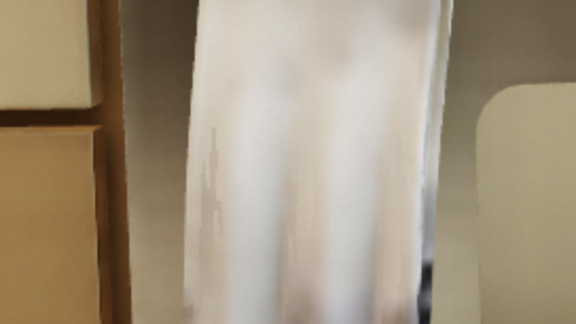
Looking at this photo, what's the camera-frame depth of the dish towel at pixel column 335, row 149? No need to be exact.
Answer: ~5 feet.
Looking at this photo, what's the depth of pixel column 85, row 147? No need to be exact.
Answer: ~5 feet.
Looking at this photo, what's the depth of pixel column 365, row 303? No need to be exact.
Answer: ~5 feet.
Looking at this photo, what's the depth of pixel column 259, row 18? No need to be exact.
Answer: ~5 feet.
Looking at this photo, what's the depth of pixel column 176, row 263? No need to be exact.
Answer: ~5 feet.
